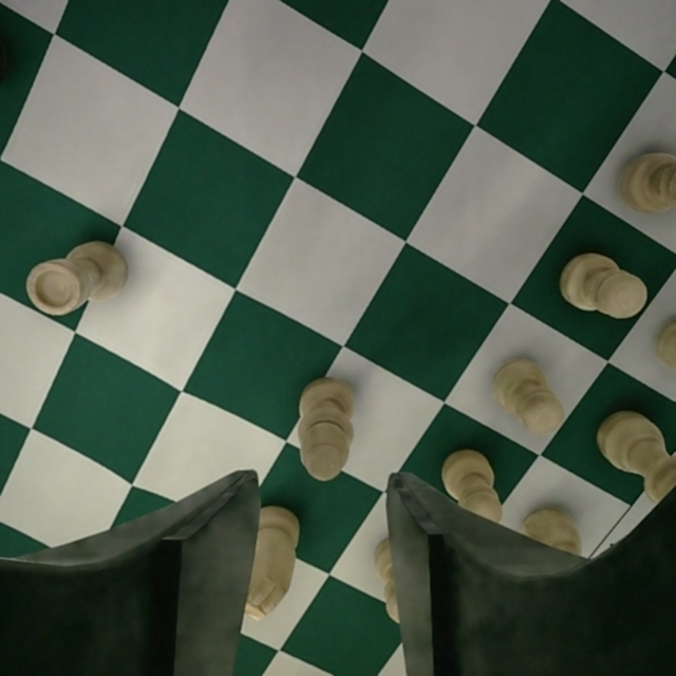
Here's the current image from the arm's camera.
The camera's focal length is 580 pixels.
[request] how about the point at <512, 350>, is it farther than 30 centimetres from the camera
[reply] No.
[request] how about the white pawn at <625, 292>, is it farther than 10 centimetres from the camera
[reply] Yes.
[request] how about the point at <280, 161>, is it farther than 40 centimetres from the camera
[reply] No.
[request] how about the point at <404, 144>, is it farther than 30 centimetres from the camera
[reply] No.
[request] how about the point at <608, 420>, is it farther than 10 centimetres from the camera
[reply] Yes.
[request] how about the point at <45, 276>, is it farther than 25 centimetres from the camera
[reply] No.
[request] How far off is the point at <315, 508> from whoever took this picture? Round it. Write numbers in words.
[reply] Twenty centimetres.
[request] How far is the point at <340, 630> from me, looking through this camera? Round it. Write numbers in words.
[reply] Twenty-one centimetres.
